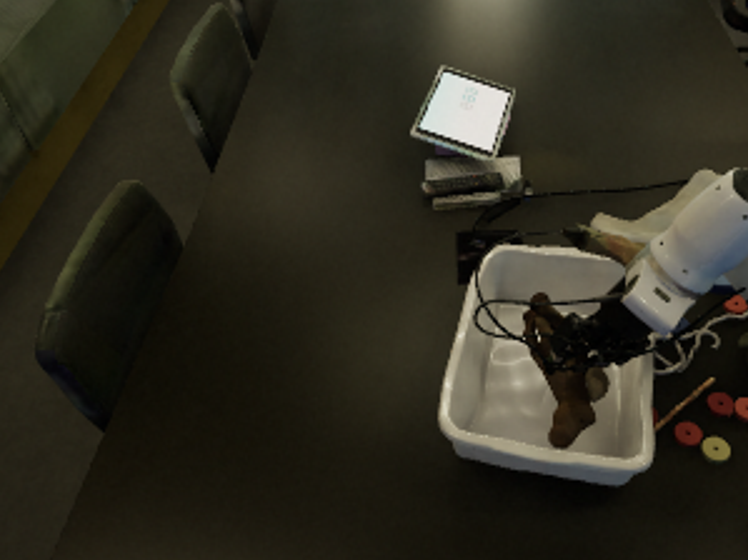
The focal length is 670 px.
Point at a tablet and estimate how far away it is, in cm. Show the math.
Pixel: (451, 121)
Edges: (425, 100), (504, 126)
Size in the image = √((504 - 425)² + (126 - 100)²) = 83 px
Physical size ≈ 17.5 cm
Depth = focal length × physical size / size in the image = 670 × 17.5 / 83 = 141.3 cm
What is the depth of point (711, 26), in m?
1.71
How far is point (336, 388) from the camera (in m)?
1.04
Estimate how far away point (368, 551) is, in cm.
86.2
